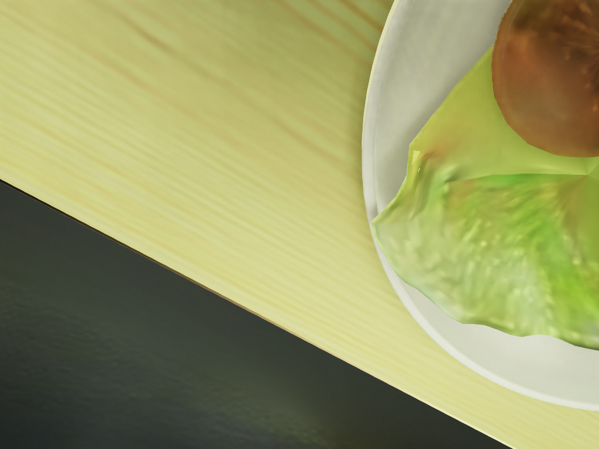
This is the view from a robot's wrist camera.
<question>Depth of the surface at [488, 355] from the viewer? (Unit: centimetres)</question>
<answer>22.1 cm</answer>
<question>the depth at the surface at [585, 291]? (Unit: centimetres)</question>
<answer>21.9 cm</answer>
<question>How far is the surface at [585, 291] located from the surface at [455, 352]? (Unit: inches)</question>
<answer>2.0 in</answer>
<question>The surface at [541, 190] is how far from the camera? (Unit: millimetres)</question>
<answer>208 mm</answer>
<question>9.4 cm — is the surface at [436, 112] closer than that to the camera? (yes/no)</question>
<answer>no</answer>
